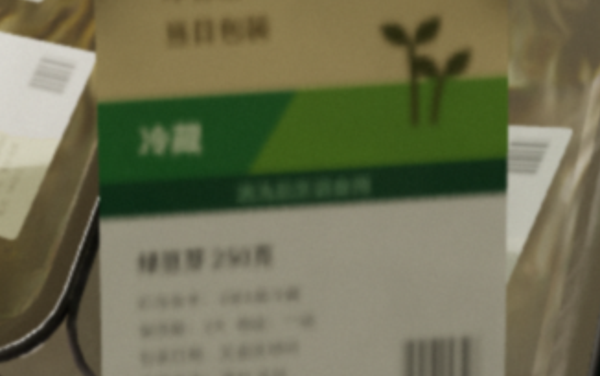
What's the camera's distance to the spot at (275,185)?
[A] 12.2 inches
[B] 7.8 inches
B
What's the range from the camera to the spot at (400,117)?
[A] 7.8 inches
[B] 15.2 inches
A
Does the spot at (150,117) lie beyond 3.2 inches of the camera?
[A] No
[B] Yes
B
